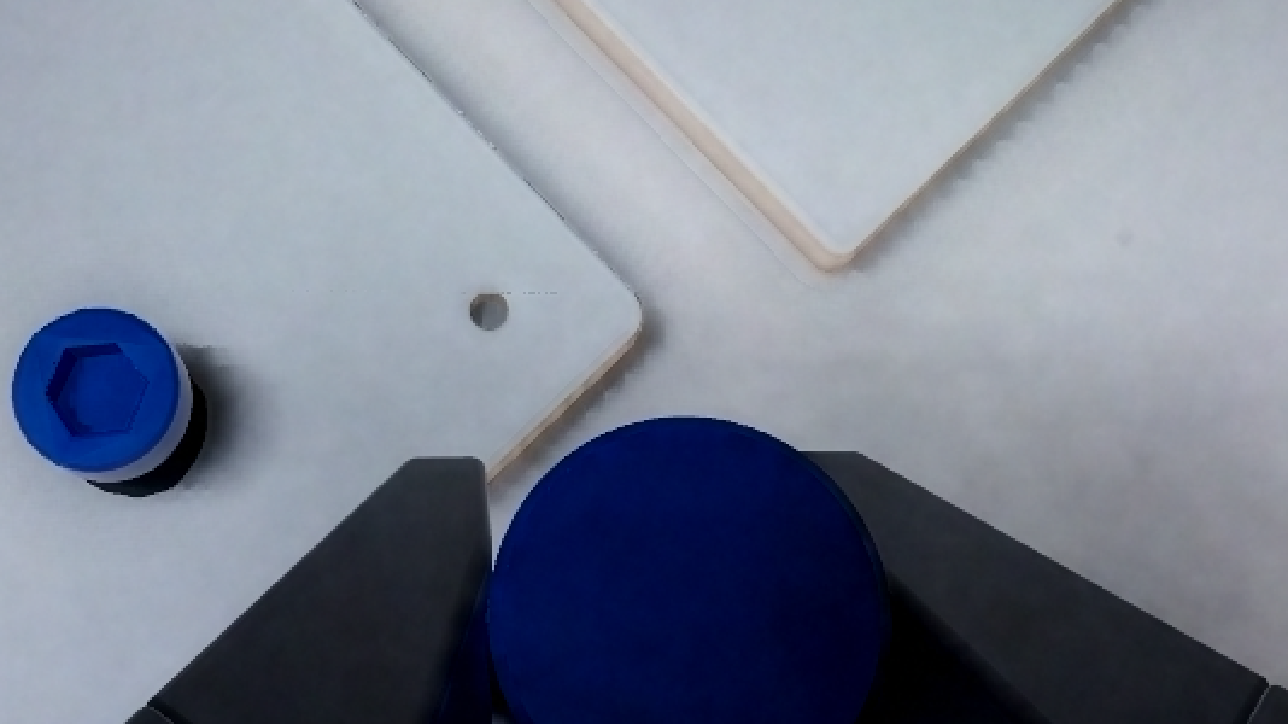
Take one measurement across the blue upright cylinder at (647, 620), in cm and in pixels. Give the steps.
Actual size ~ 1.6 cm
Opposite edges: (487, 620), (892, 620)
Size in pixels = 892 - 487 = 405 px
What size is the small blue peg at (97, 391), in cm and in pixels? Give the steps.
Actual size ~ 1.4 cm
Opposite edges: (21, 353), (182, 434)
Size in pixels = sqrt((182 - 21)**2 + (434 - 353)**2) = 180 px
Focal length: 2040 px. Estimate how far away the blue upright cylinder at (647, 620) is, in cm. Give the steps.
Depth = focal length * actual size / size in pixels = 2040 * 1.6 / 405 = 8.1 cm
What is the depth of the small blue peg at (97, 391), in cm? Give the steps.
Depth = focal length * actual size / size in pixels = 2040 * 1.4 / 180 = 15.9 cm
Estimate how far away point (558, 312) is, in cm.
17.7
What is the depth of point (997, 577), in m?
0.087
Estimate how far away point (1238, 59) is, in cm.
19.4
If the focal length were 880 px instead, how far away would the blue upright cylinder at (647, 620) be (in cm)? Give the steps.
Depth = focal length * actual size / size in pixels = 880 * 1.6 / 405 = 3.5 cm
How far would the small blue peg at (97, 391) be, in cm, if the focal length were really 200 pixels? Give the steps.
Depth = focal length * actual size / size in pixels = 200 * 1.4 / 180 = 1.6 cm
